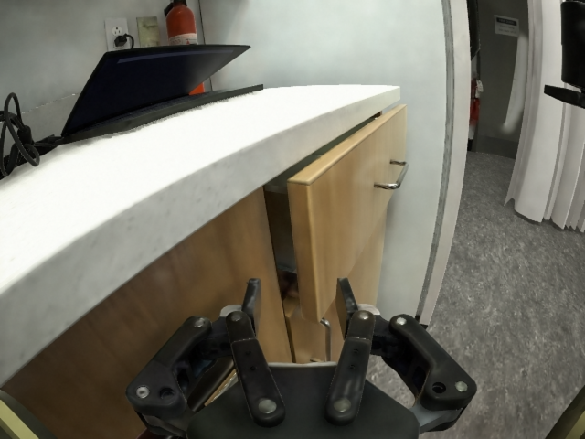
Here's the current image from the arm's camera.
Of the black laptop at (122, 106) and the point at (235, 352), is the latter farther from the camera? True or false?
false

Which is at a greater distance from the camera, the coiled black cable at (27, 136) or the point at (501, 428)?
point at (501, 428)

the point at (238, 207) vs the white panel at (453, 137), which is further away
white panel at (453, 137)

Give the depth of the point at (419, 345) relative to the camera. Report lengths in cm. Number only.
10.8

